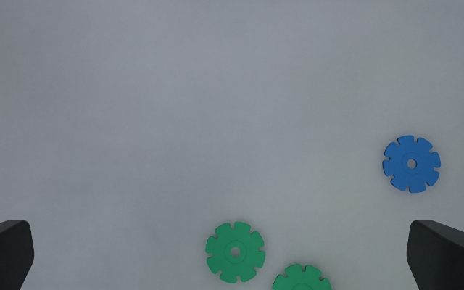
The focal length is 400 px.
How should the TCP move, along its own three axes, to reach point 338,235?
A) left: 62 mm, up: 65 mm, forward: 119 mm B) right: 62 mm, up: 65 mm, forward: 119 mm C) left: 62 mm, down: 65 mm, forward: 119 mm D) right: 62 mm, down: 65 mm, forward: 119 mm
D
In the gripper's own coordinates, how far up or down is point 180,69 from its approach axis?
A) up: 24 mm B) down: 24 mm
A
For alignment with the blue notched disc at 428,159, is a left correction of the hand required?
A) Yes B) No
B
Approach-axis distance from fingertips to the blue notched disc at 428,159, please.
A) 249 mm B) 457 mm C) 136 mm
C
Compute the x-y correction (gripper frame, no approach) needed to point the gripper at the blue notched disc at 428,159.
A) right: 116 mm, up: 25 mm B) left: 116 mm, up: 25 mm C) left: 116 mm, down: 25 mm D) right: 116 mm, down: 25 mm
D
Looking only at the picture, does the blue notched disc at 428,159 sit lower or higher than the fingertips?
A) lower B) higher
B
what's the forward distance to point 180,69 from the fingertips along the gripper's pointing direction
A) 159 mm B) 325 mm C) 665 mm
A
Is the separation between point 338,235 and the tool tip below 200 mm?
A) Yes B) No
A
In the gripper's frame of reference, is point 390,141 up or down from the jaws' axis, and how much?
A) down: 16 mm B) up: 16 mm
A
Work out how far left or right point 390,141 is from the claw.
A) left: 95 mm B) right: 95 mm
B
